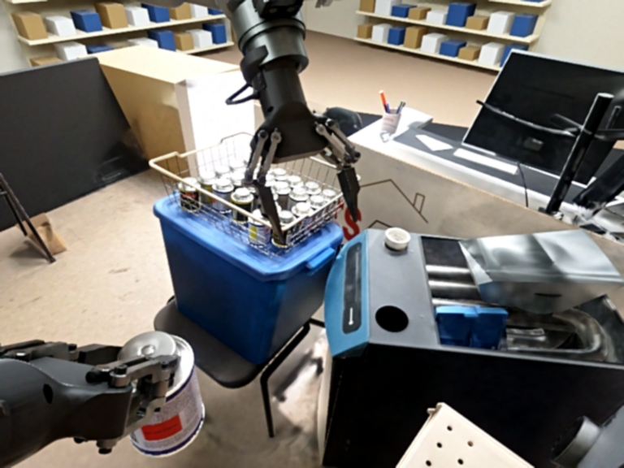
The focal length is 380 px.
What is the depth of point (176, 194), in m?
1.329
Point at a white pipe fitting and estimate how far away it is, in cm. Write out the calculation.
Pixel: (392, 237)
Endpoints: (384, 236), (407, 243)
Size in the image = √((407 − 384)² + (243 − 236)²) = 24 px
True size ≈ 7.5 cm
Depth = focal length × true size ÷ size in the image = 380 × 7.5 ÷ 24 = 118.8 cm
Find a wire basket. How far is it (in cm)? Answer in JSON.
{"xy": [257, 219], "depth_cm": 99.1}
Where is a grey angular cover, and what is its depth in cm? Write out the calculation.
Pixel: (525, 271)
Endpoints: (473, 279), (614, 267)
Size in the image = √((614 − 473)² + (279 − 267)²) = 142 px
True size ≈ 38.5 cm
Depth = focal length × true size ÷ size in the image = 380 × 38.5 ÷ 142 = 103.0 cm
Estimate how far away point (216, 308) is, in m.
1.263
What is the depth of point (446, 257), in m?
1.318
